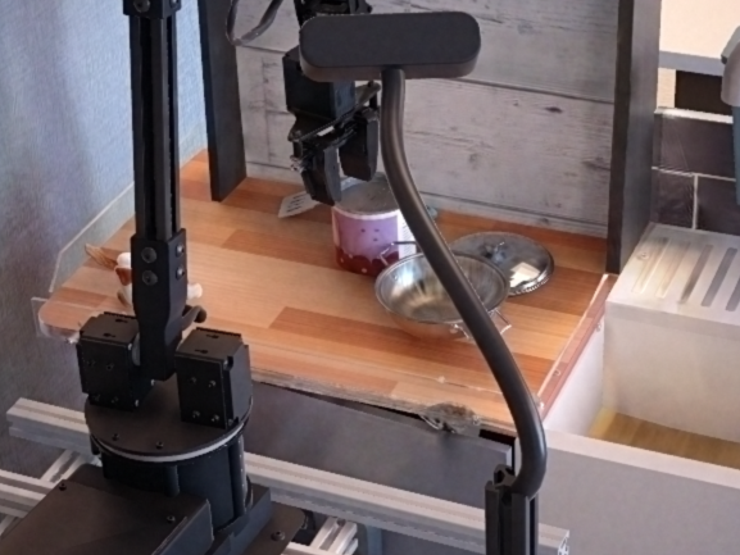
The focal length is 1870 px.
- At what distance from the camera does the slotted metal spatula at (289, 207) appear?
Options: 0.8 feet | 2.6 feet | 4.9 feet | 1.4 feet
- 4.9 feet
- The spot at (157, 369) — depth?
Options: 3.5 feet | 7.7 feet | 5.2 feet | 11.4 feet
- 3.5 feet
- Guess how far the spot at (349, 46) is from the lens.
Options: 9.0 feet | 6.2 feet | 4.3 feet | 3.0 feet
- 3.0 feet
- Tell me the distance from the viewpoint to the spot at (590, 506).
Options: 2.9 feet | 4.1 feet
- 4.1 feet
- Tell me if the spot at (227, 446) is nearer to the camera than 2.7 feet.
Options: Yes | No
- No
